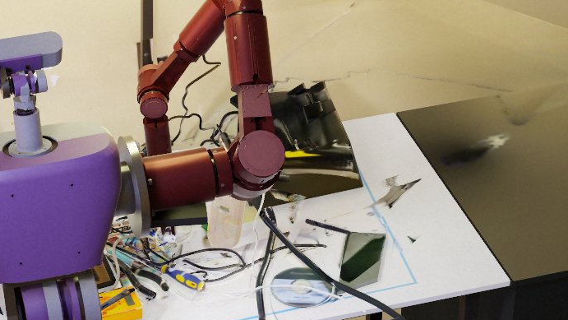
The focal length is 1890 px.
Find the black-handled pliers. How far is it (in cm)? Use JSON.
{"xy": [159, 279], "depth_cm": 362.6}
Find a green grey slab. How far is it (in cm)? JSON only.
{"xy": [357, 264], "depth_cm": 367.0}
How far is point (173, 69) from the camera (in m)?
3.445
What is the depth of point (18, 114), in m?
3.093
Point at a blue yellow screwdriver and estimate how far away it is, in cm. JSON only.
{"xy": [189, 278], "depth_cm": 361.1}
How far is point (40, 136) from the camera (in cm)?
309.5
